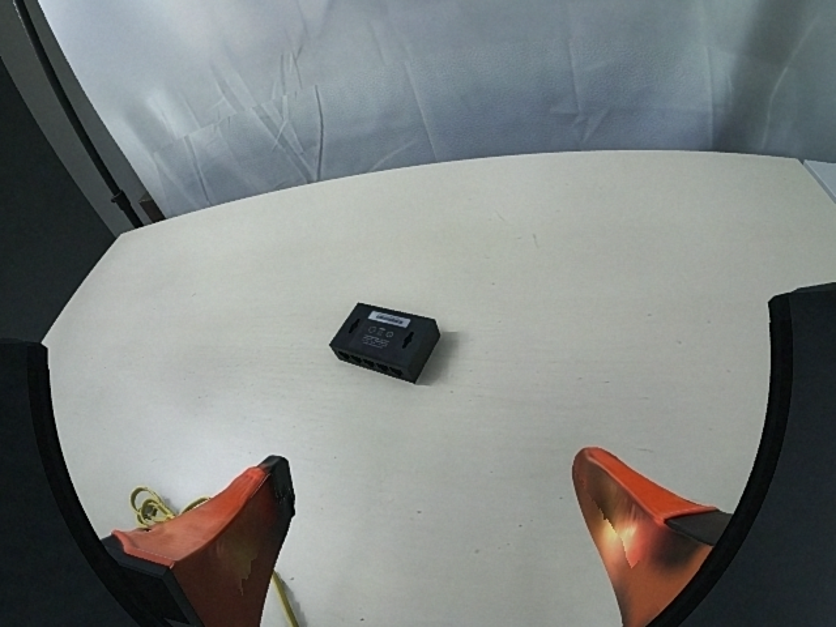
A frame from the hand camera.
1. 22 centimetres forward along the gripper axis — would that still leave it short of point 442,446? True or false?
false
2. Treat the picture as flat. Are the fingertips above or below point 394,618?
above
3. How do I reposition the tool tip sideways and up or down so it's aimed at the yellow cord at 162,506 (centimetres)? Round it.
23 centimetres to the left, 15 centimetres down
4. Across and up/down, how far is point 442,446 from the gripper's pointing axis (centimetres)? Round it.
1 centimetre to the right, 8 centimetres down
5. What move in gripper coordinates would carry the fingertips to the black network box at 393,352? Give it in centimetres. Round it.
3 centimetres to the left, 3 centimetres down, 20 centimetres forward
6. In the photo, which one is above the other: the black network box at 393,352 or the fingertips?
the black network box at 393,352
